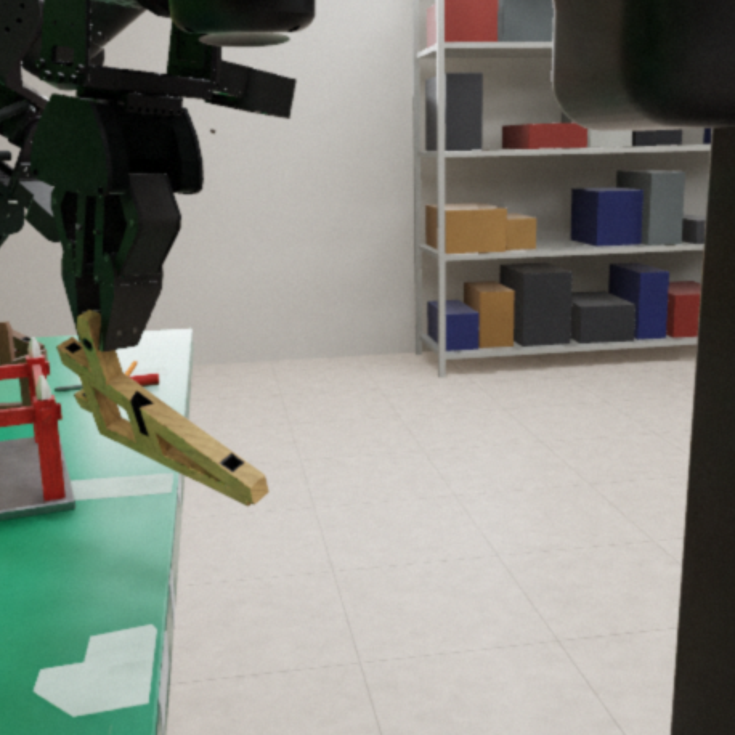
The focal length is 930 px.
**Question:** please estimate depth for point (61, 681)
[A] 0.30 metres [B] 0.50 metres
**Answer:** [B]

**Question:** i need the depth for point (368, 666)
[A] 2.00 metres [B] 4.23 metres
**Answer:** [A]

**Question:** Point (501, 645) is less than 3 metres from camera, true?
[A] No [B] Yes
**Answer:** [B]

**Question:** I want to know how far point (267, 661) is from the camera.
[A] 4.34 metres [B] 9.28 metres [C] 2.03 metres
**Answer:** [C]

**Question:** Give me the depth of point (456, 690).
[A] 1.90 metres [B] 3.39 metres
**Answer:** [A]

